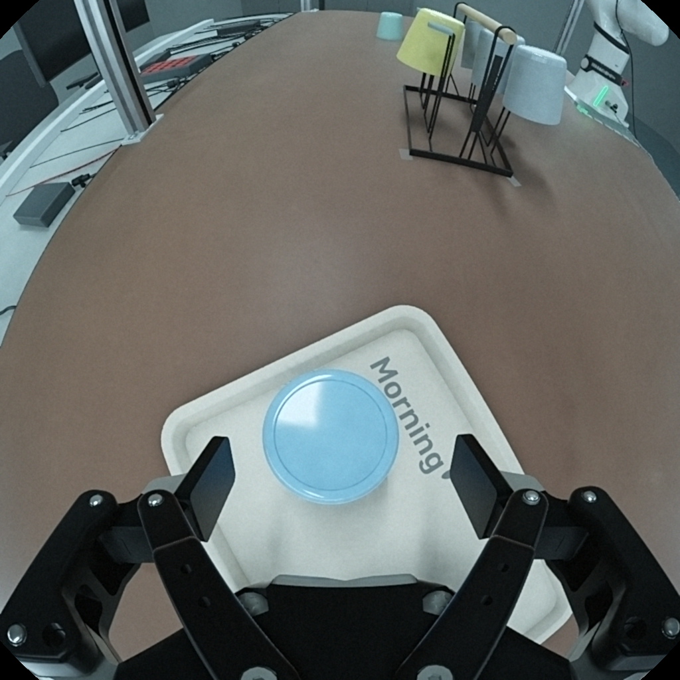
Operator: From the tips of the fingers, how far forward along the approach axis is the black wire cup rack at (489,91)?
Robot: around 16.2 cm
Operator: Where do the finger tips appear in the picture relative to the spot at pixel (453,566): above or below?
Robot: above
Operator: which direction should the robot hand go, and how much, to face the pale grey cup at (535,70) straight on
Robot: right: 19.9 cm and up: 29.6 cm
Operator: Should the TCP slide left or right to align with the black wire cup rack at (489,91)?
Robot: right
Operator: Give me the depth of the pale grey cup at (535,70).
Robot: around 18.8 cm
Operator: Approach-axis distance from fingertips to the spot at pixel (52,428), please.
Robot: around 5.4 cm
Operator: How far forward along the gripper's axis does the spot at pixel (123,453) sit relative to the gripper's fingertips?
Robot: around 5.2 cm
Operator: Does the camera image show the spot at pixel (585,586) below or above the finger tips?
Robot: below
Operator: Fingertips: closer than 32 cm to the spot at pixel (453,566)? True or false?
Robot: true
